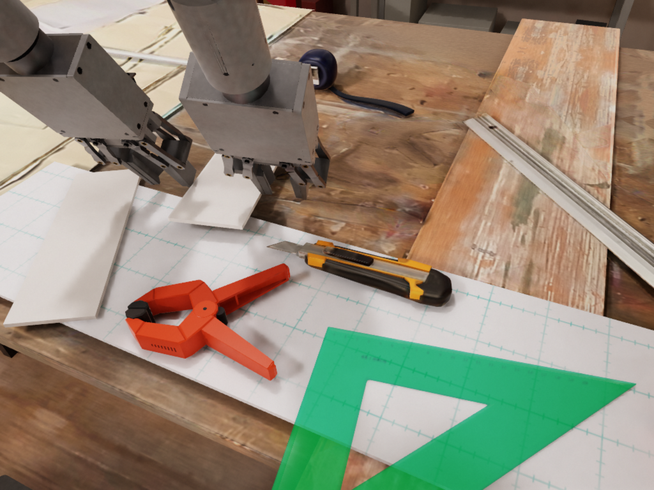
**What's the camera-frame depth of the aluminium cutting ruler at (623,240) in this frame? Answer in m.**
It's about 0.514 meters away.

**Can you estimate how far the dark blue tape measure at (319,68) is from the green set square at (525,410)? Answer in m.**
0.602 meters

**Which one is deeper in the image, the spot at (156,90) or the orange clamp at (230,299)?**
Looks like the spot at (156,90).

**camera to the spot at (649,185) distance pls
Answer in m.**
Approximately 0.607 meters.

